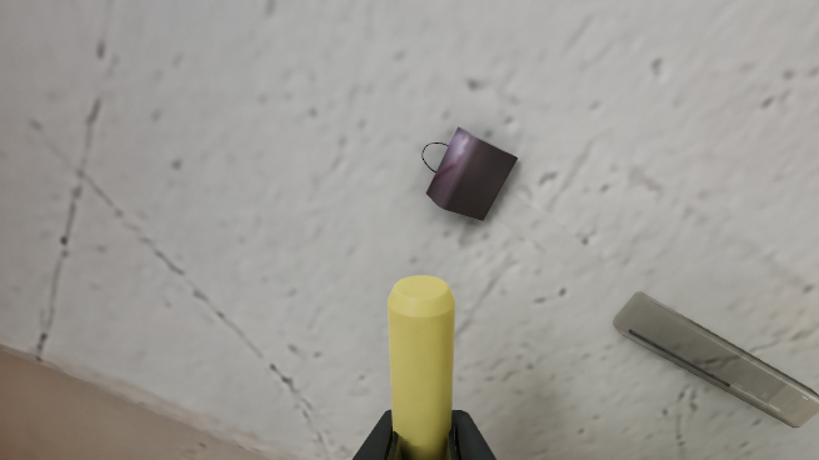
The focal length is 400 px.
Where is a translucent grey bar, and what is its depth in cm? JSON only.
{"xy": [778, 394], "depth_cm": 12.6}
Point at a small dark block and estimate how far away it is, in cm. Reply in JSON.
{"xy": [470, 166], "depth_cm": 9.9}
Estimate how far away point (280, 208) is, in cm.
11.4
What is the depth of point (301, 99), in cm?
10.3
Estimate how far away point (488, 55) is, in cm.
9.9
